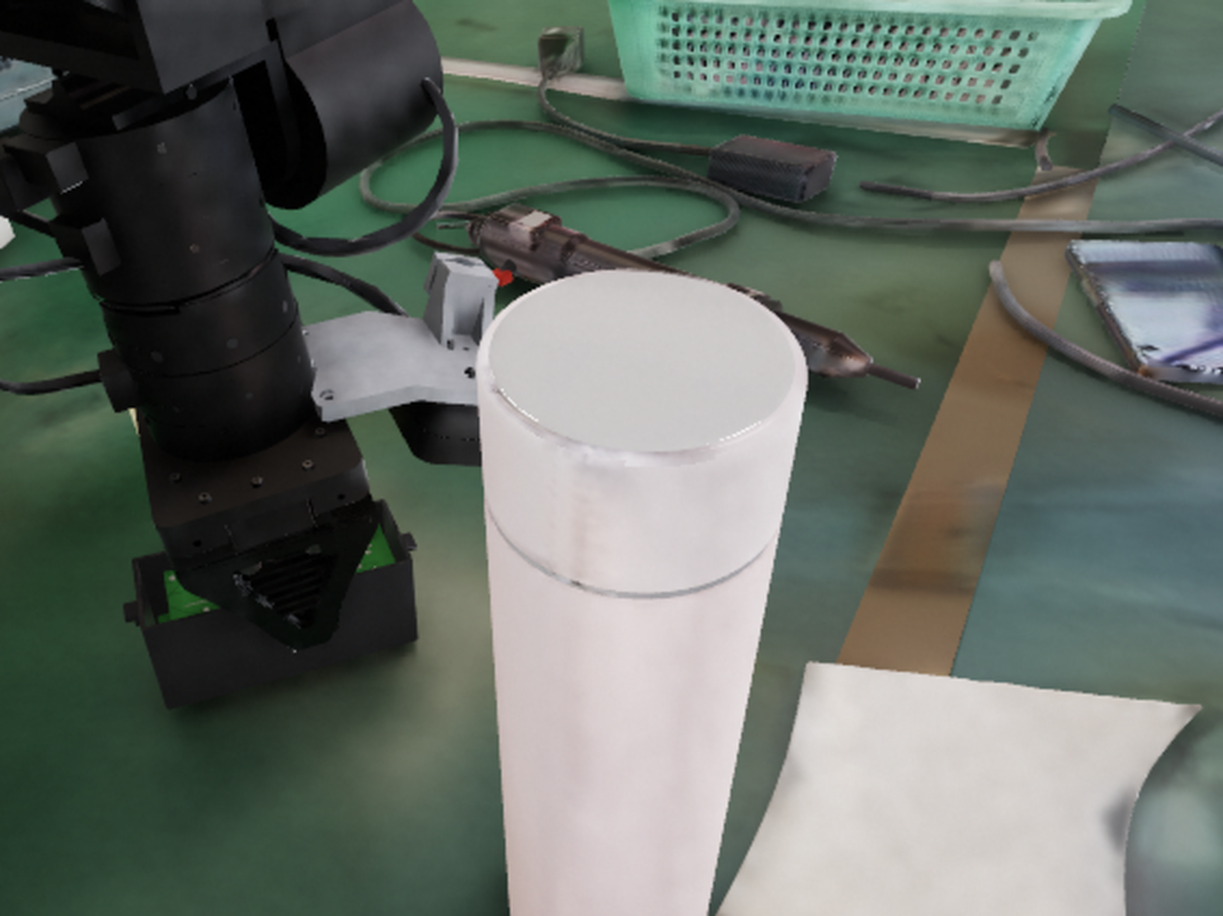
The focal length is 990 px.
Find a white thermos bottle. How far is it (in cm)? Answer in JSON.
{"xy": [662, 679], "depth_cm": 19.6}
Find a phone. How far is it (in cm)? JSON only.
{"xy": [1141, 294], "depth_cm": 55.7}
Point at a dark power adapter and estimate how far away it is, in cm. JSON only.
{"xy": [757, 165], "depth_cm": 69.2}
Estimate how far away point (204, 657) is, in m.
0.366
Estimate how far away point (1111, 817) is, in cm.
32.7
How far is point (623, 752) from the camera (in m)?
0.211
